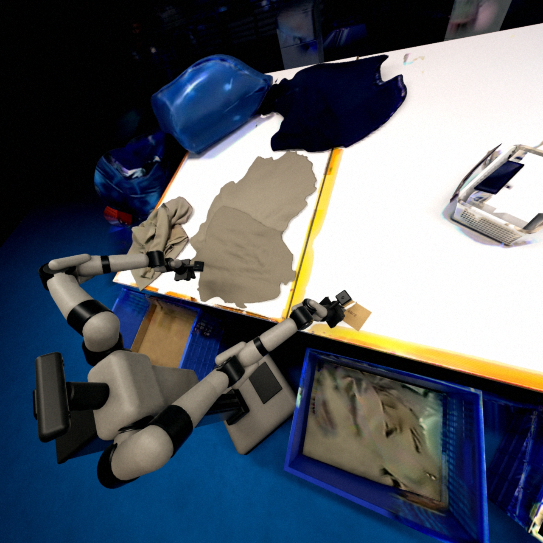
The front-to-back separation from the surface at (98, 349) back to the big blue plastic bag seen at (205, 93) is 0.91 m.
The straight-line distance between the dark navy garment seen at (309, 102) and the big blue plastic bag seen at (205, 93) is 0.69 m.
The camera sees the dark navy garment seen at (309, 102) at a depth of 1.45 m.
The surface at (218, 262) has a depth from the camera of 1.20 m.
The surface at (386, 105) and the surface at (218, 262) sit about 1.29 m from each other.
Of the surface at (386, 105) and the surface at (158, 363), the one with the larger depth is the surface at (158, 363).
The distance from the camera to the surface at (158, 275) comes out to 1.34 m.
